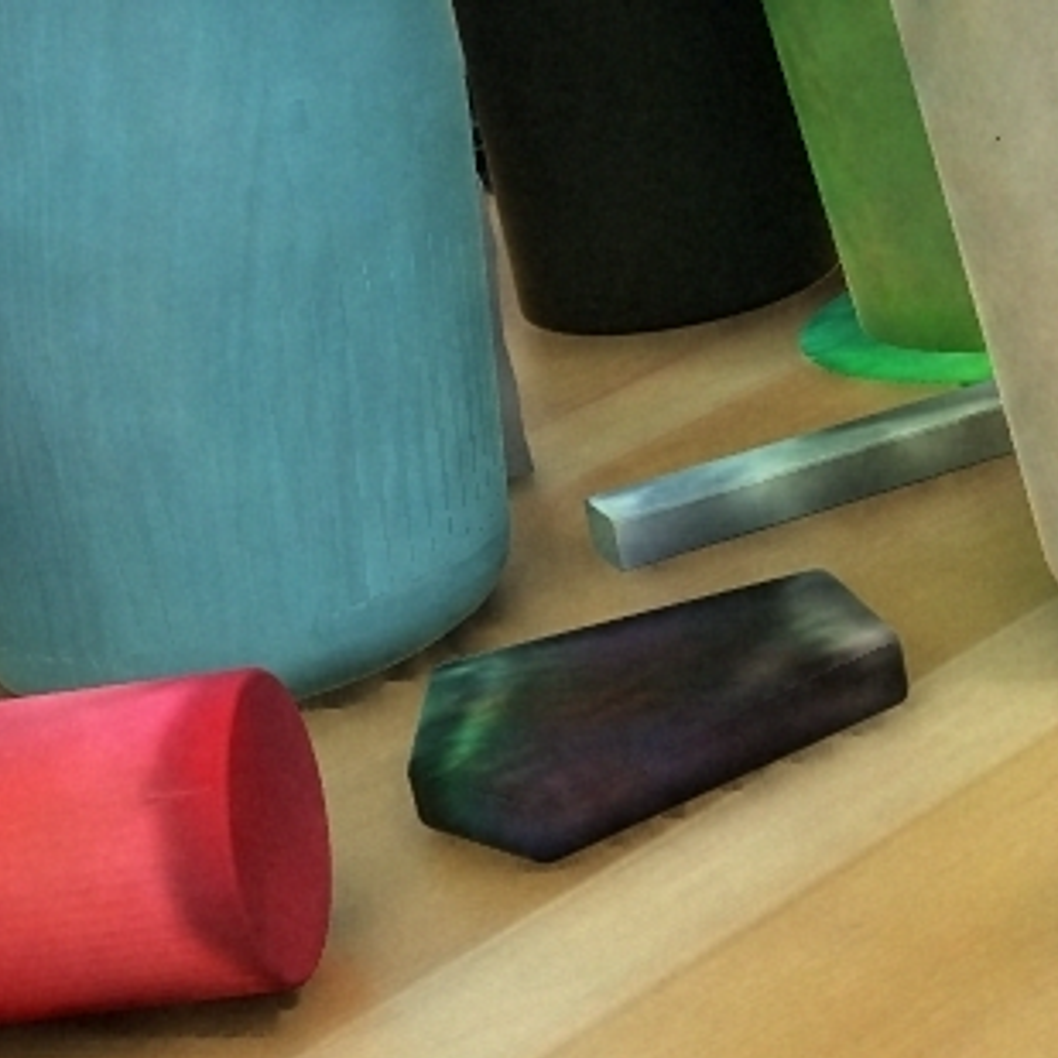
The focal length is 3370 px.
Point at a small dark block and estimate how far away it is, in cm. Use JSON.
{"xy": [679, 734], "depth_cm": 39.2}
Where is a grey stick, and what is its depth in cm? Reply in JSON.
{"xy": [689, 515], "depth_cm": 47.5}
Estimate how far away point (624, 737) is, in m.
0.393
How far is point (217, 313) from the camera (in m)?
0.416
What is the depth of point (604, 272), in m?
0.581
